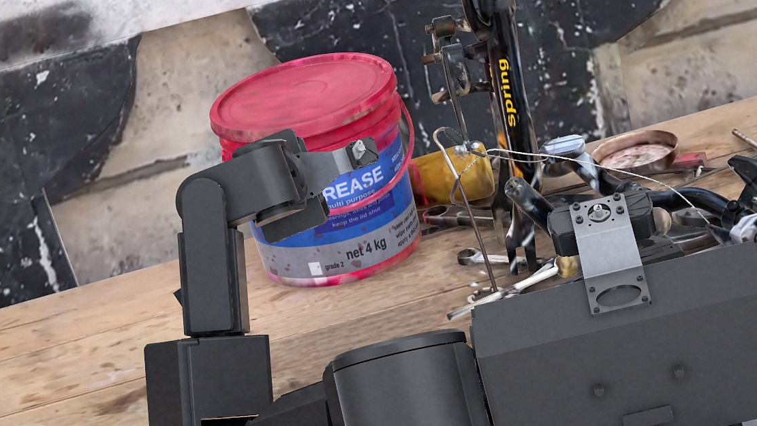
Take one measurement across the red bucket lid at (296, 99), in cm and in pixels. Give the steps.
True size ≈ 20.7 cm
Edges: (210, 121), (395, 74)
Size in the image = √((395 - 210)² + (121 - 74)²) = 191 px
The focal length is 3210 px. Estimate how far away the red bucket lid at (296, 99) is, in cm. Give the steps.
Distance = focal length × true size / size in the image = 3210 × 20.7 / 191 = 347.9 cm
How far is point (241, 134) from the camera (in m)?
3.449
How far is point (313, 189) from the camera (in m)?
3.211
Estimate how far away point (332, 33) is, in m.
3.709
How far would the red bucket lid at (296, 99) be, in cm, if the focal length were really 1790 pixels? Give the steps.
Distance = focal length × true size / size in the image = 1790 × 20.7 / 191 = 194.0 cm
